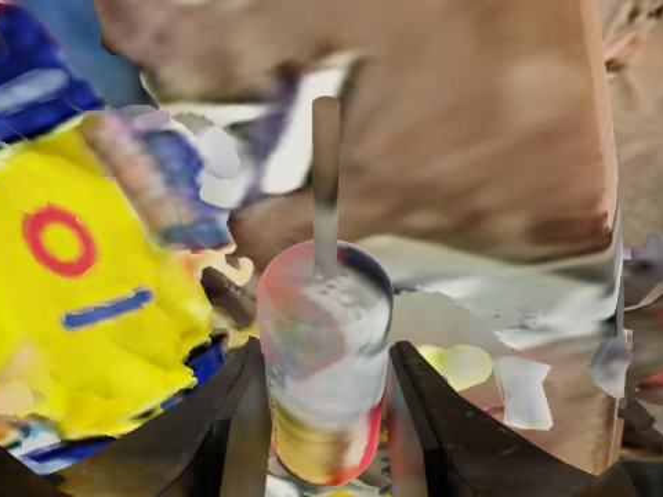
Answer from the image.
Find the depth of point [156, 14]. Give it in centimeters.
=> 19.3 cm
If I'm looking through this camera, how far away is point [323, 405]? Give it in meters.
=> 0.128 m
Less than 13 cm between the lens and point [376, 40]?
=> no
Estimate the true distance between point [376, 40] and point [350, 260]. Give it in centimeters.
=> 7.1 cm
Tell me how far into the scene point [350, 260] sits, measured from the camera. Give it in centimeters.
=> 12.4 cm
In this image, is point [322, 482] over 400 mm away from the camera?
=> no
